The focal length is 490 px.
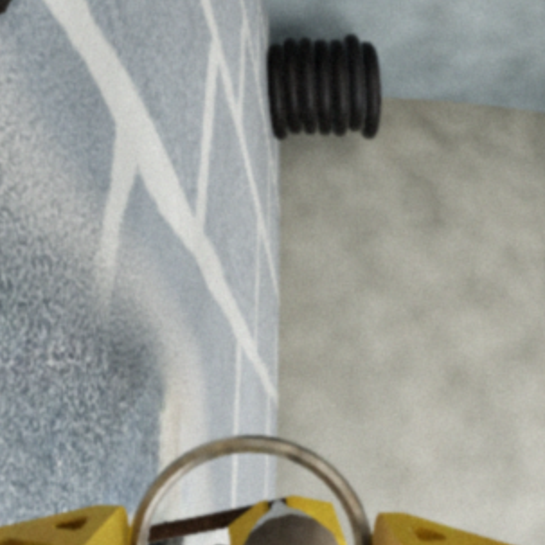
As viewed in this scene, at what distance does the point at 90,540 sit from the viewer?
0.219ft

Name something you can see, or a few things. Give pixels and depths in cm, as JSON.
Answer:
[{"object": "large metal ring", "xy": [310, 457], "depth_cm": 9.0}]

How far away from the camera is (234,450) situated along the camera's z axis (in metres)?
0.091

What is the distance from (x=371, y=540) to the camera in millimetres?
84

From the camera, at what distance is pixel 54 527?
0.071 m

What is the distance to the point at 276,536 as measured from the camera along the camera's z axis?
0.154ft
